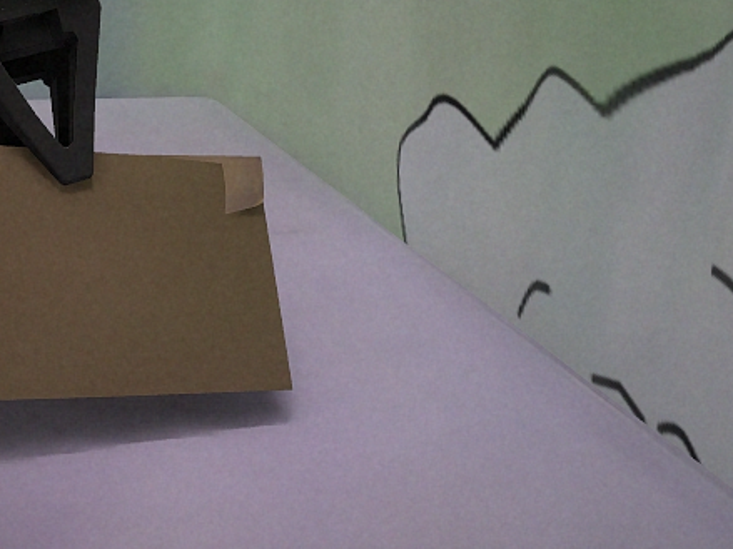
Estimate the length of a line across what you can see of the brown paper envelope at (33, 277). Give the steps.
Actual size ≈ 10.4 cm
Edge pixels: (33, 153), (33, 398)
Size in pixels = 398 − 153 = 245 px
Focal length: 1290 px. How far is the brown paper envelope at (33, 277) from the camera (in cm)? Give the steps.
Distance = focal length × actual size / size in pixels = 1290 × 10.4 / 245 = 54.8 cm
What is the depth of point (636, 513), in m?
0.521
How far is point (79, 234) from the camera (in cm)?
54.4
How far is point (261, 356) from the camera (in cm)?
56.1
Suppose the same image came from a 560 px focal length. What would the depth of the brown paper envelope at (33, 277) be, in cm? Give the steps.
Distance = focal length × actual size / size in pixels = 560 × 10.4 / 245 = 23.8 cm
